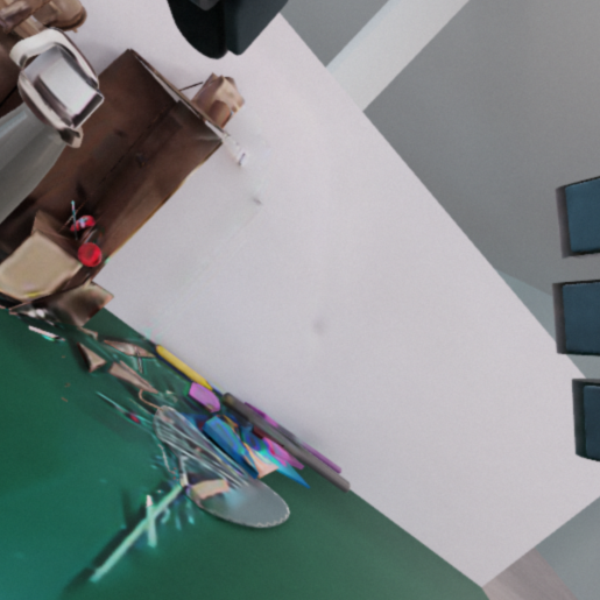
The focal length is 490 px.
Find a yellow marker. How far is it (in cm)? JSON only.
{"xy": [189, 371], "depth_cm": 70.9}
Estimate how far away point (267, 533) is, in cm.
54.3
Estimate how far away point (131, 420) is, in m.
0.51
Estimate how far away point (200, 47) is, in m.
0.12
